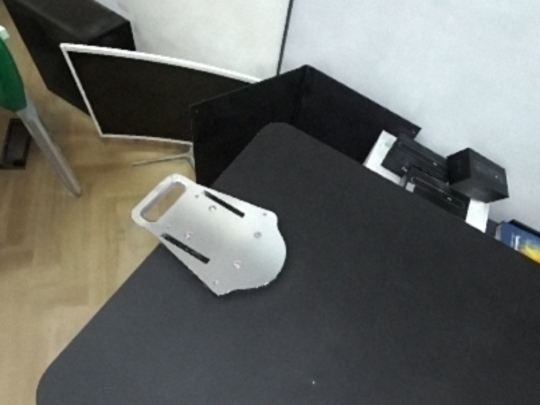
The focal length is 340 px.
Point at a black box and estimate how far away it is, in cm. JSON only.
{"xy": [406, 156], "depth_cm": 104.2}
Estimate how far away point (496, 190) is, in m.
1.02
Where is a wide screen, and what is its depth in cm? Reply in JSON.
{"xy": [126, 82], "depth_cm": 125.5}
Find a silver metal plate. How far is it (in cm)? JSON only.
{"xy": [234, 249], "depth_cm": 60.8}
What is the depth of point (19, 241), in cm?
126.3
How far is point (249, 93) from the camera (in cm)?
107.7
